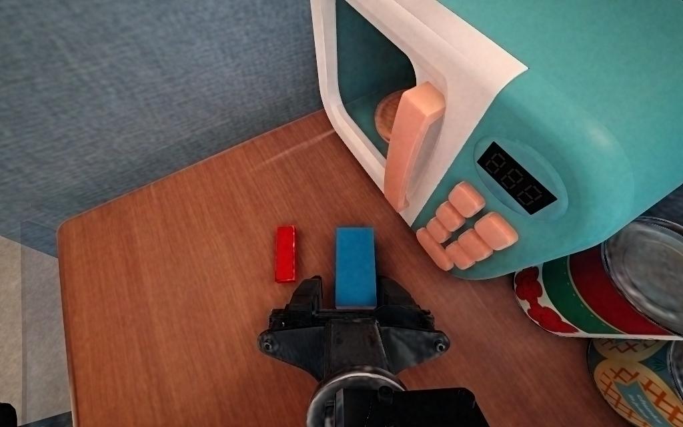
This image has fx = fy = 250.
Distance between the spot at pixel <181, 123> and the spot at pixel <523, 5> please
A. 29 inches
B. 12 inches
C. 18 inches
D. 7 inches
B. 12 inches
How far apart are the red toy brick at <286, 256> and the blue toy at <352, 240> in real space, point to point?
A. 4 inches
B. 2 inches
B. 2 inches
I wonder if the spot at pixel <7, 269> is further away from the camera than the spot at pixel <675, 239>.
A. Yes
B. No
A. Yes
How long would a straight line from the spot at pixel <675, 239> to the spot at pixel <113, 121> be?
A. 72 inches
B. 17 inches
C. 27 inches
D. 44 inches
B. 17 inches
